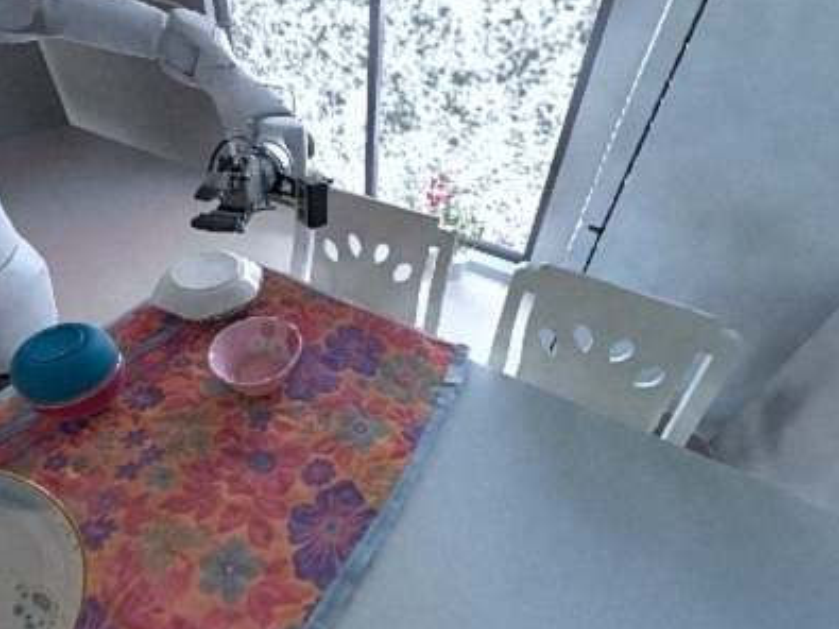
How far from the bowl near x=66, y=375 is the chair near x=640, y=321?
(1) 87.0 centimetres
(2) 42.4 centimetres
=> 1
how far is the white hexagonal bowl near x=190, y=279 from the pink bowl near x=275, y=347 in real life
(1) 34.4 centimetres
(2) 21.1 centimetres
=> 2
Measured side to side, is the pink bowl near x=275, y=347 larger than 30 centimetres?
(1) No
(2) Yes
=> 1
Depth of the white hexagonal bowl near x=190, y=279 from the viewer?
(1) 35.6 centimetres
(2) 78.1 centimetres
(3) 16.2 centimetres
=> 2
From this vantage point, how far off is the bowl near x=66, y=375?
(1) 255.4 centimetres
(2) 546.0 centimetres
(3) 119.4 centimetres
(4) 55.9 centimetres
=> 4
